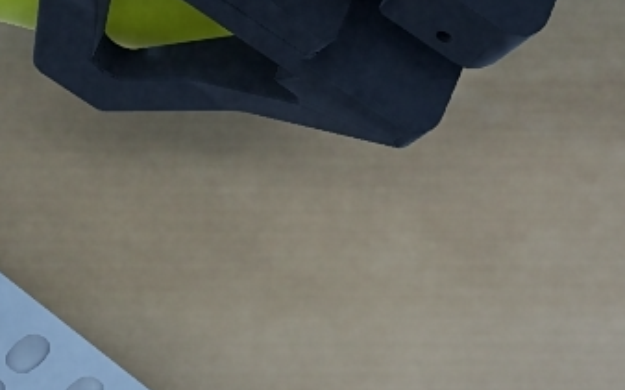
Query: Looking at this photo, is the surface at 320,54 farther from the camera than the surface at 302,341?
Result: No
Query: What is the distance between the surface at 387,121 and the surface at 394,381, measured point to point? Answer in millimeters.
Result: Approx. 139 mm
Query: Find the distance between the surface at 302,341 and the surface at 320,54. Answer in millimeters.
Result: Approx. 145 mm
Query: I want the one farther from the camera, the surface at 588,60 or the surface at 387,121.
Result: The surface at 588,60
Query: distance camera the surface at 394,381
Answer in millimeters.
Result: Approx. 767 mm
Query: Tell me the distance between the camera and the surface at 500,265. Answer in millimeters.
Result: Approx. 781 mm
